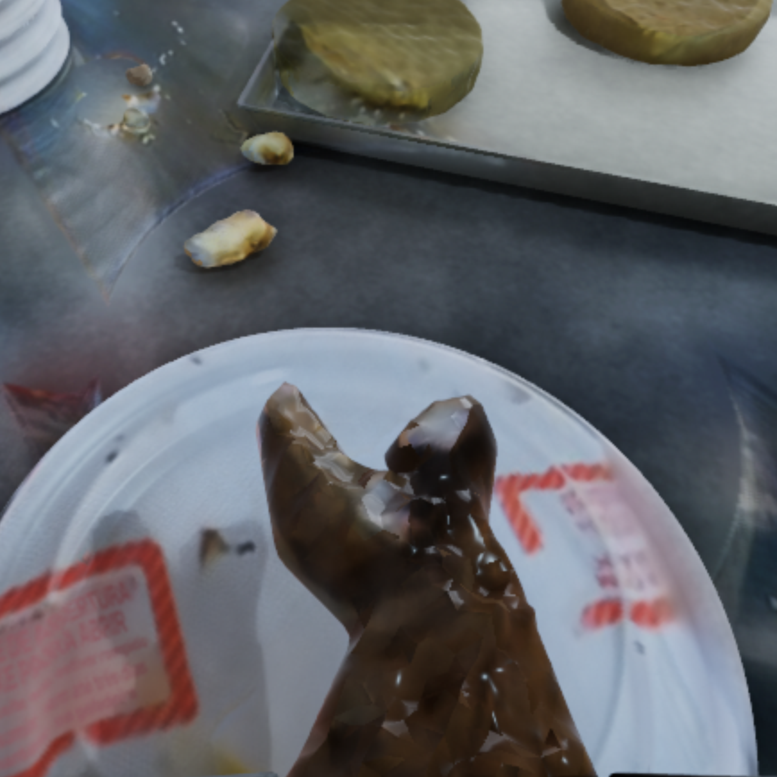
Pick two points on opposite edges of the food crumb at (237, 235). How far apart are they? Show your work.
True span ~ 2.6 cm
Edge pixels: (191, 259), (266, 222)
Span in pixels = sqrt((266 - 191)**2 + (259 - 222)**2) = 84 px
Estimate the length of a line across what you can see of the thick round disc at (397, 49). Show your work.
True span ~ 7.6 cm
Edge pixels: (274, 49), (482, 49)
Span in pixels = 482 - 274 = 208 px
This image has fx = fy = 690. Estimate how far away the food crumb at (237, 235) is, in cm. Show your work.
Distance from the camera = focal length * true span / span in pixels = 690 * 2.6 / 84 = 21.4 cm
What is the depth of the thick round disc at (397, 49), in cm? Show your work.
Distance from the camera = focal length * true span / span in pixels = 690 * 7.6 / 208 = 25.2 cm
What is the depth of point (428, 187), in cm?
23.7
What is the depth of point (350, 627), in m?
0.096
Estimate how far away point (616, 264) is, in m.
0.219
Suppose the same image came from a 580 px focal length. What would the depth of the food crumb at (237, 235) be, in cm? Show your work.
Distance from the camera = focal length * true span / span in pixels = 580 * 2.6 / 84 = 18.0 cm
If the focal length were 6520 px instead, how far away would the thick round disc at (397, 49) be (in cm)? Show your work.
Distance from the camera = focal length * true span / span in pixels = 6520 * 7.6 / 208 = 238.2 cm
